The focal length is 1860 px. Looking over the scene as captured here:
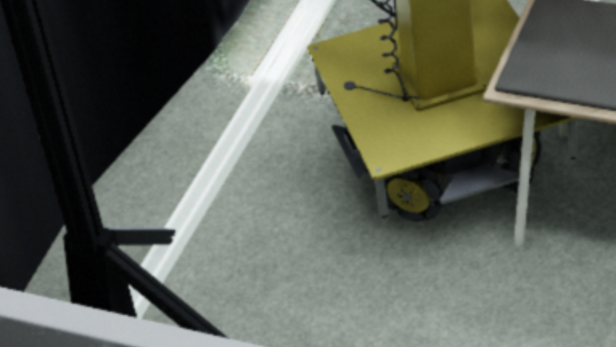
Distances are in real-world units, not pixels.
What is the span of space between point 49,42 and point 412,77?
3.219 ft

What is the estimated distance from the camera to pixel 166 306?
4047 mm

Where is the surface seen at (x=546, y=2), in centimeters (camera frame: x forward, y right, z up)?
(421.6, 53.9, 38.8)

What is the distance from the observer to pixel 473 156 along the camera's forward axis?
4291mm

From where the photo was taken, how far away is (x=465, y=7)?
13.503ft

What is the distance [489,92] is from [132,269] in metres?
0.86

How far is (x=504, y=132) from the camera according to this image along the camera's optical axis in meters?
4.17

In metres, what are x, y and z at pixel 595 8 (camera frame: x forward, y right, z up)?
(4.179, 0.645, 0.370)

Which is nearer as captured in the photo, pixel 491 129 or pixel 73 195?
pixel 73 195

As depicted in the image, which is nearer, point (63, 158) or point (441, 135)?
point (63, 158)

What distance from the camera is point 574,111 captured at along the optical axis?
13.021 feet

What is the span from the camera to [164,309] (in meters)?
4.06

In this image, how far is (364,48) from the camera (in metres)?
4.44

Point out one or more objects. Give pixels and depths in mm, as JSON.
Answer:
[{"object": "small dark-topped furniture", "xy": [591, 37], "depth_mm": 4109}]

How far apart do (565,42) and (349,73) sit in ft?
1.79

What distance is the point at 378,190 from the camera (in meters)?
4.16

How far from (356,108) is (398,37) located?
0.26m
